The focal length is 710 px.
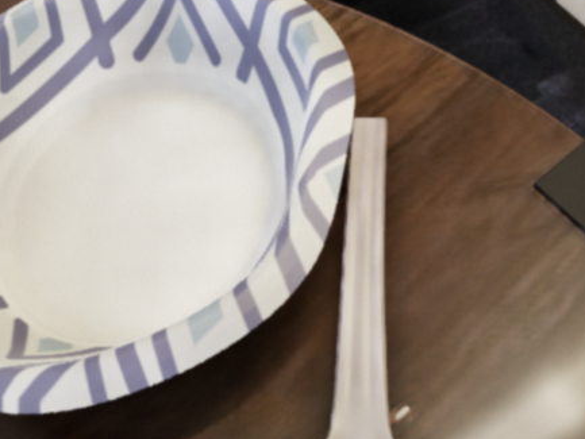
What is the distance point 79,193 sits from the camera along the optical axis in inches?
8.84

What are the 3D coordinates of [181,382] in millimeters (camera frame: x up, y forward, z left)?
(-44, 190, 31)

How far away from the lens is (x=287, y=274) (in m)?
0.162

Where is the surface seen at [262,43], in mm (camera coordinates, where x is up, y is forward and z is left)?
(53, 211, 10)

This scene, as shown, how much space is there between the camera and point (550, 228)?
0.194 metres

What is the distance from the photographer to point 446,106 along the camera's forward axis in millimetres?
220

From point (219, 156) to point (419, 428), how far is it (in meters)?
0.104

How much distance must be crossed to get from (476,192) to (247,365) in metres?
0.083

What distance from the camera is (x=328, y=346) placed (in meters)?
0.188

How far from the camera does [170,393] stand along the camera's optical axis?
18.9 cm

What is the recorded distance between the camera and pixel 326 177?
173 millimetres

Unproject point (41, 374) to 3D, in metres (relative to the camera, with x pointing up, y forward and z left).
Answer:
(-0.035, 0.153, 0.058)

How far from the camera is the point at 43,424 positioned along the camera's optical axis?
190 mm

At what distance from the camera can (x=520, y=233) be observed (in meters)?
0.195
